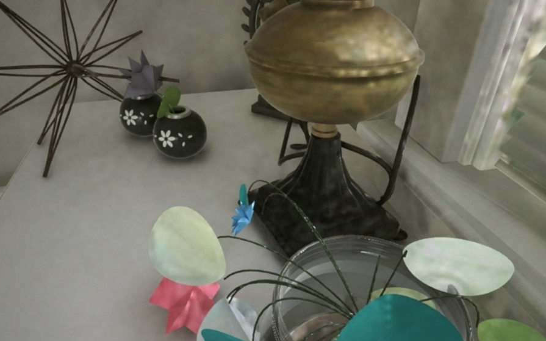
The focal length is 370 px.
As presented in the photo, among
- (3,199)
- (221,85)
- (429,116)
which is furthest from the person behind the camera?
(221,85)

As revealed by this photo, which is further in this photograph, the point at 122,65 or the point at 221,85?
the point at 221,85

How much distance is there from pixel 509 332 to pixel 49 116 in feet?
1.75

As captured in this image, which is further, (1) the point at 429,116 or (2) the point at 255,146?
(2) the point at 255,146

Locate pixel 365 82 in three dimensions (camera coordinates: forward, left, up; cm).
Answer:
(24.0, -5.9, 5.7)

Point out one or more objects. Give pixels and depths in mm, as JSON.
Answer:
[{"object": "table lamp", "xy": [337, 30], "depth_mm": 240}, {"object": "metal starburst ornament", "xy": [75, 67], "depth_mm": 460}, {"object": "black flower-patterned pot", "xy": [180, 127], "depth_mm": 451}, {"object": "colourful flower decoration", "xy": [421, 325], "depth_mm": 113}]

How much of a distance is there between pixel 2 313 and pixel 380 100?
32.6 centimetres

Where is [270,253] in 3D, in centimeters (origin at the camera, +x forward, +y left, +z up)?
(34.3, 0.2, -7.6)

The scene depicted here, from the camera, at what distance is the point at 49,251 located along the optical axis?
341 millimetres

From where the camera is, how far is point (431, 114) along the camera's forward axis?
1.130 feet

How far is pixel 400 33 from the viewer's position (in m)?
0.25

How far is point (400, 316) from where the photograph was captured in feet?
0.37

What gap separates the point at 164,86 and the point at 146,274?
421 mm

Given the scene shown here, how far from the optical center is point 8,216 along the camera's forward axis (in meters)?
0.38

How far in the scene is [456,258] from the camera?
19.5cm

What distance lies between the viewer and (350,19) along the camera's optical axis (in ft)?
0.80

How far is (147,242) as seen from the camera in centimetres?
35.3

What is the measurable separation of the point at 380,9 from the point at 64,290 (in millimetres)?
329
